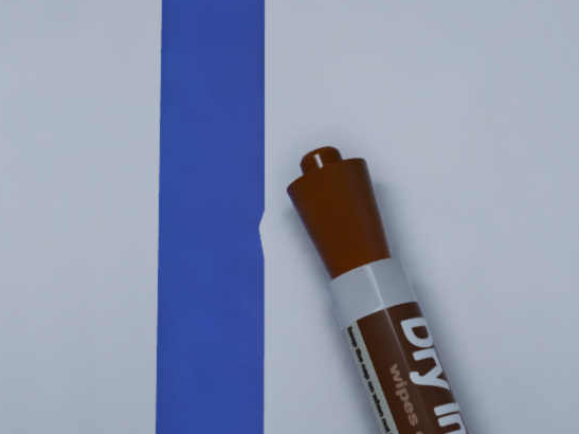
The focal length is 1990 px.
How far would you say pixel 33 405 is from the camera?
17.13 inches

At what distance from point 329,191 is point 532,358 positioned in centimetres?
5.8

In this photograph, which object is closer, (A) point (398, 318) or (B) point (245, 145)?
(A) point (398, 318)

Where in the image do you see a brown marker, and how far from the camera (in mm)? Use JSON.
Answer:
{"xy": [398, 338], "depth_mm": 417}

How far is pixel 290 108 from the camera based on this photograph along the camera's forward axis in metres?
0.448

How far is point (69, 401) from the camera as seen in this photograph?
1.427 feet

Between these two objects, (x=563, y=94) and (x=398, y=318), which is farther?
(x=563, y=94)

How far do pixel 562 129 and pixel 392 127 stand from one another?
0.124 ft

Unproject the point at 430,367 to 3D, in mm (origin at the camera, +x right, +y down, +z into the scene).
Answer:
(30, 32, 417)

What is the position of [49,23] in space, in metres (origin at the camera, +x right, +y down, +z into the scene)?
(-0.055, -0.044, 0.455)

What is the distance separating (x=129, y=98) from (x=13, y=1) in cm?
3.6

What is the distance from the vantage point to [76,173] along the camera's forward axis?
1.466ft

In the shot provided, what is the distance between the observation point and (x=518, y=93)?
0.447m

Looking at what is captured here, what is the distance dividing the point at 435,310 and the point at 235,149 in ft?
0.189

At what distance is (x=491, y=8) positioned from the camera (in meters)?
0.452

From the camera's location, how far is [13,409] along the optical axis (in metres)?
0.435

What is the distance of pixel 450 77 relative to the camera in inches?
17.65
